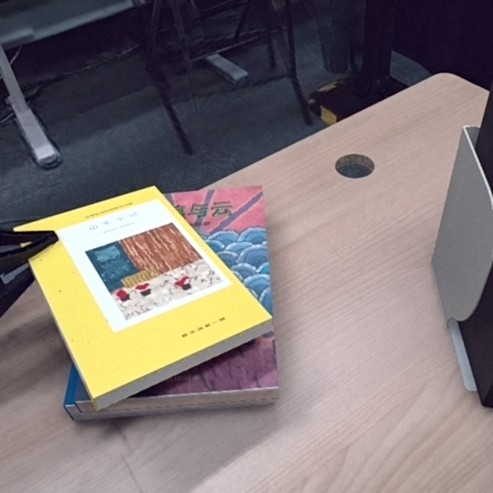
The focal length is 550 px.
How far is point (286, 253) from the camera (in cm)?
58.6
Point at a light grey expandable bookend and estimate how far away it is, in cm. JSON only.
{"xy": [468, 192], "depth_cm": 42.5}
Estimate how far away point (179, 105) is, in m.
2.079
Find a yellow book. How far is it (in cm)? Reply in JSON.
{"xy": [149, 289], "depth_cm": 44.7}
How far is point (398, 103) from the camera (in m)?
0.765
